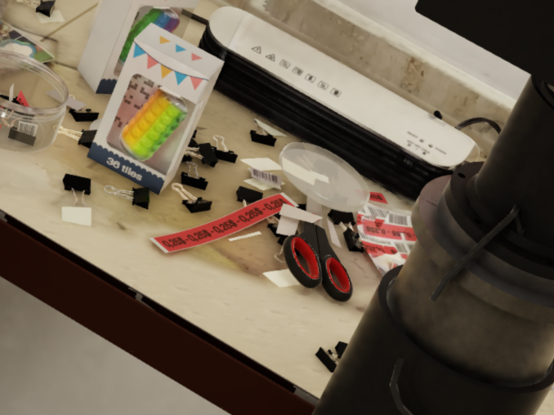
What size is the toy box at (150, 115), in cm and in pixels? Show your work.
Real size: about 14.6 cm
Opposite edges: (124, 176), (183, 40)
Size in pixels = sqrt((183 - 124)^2 + (176 - 40)^2) = 148 px
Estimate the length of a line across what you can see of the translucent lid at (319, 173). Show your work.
Real size: about 10.2 cm
Opposite edges: (282, 151), (366, 202)
Size in pixels = sqrt((366 - 282)^2 + (202 - 151)^2) = 98 px
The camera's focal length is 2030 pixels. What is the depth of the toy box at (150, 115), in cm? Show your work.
Distance from the camera = focal length * real size / size in pixels = 2030 * 14.6 / 148 = 200.3 cm
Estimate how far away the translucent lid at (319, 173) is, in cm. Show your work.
Distance from the camera = focal length * real size / size in pixels = 2030 * 10.2 / 98 = 211.3 cm
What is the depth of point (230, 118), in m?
2.14
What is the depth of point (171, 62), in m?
1.89
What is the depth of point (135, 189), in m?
1.95
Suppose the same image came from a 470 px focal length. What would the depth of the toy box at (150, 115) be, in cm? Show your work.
Distance from the camera = focal length * real size / size in pixels = 470 * 14.6 / 148 = 46.4 cm
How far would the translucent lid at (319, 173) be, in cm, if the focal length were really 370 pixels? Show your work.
Distance from the camera = focal length * real size / size in pixels = 370 * 10.2 / 98 = 38.5 cm
